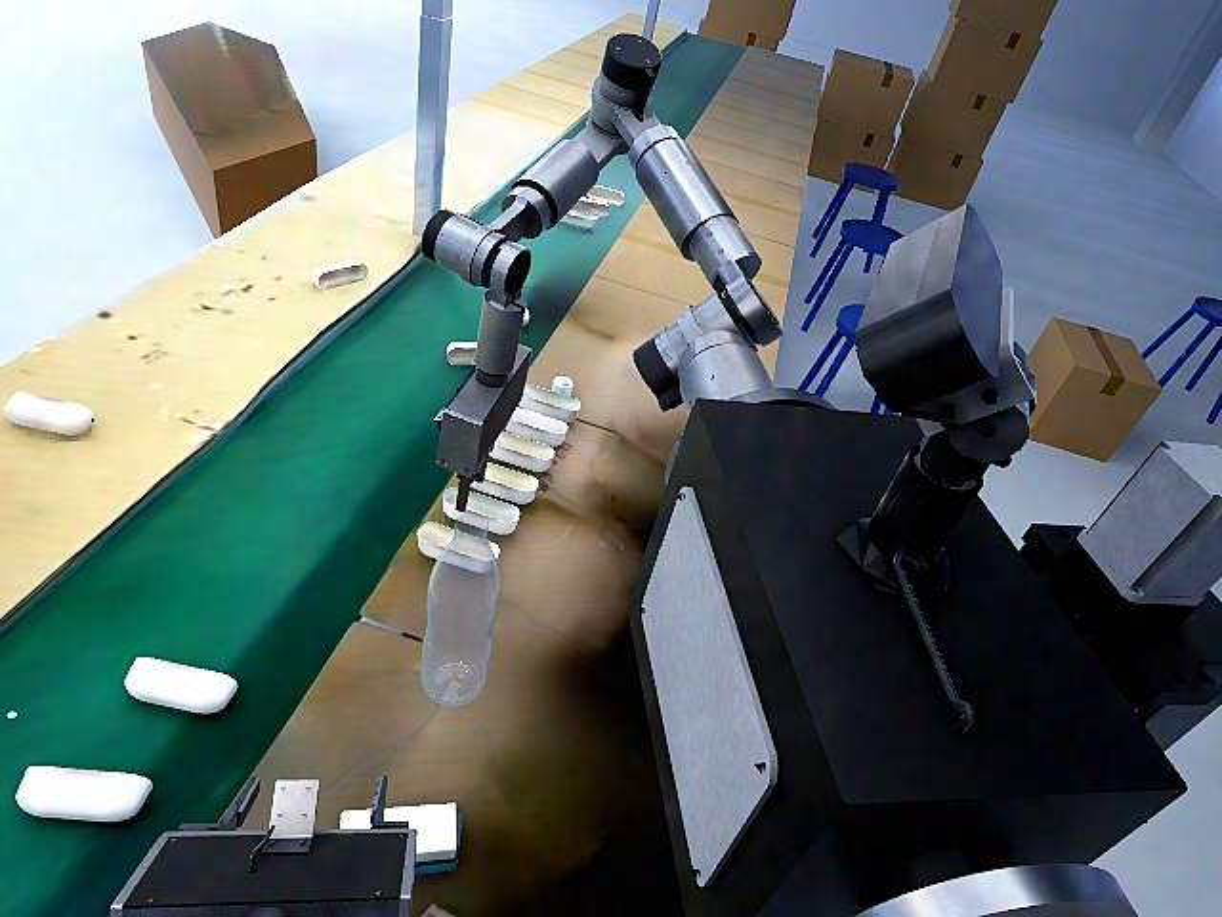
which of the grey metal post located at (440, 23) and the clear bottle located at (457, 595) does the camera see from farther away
The grey metal post
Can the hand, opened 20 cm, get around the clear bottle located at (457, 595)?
Yes
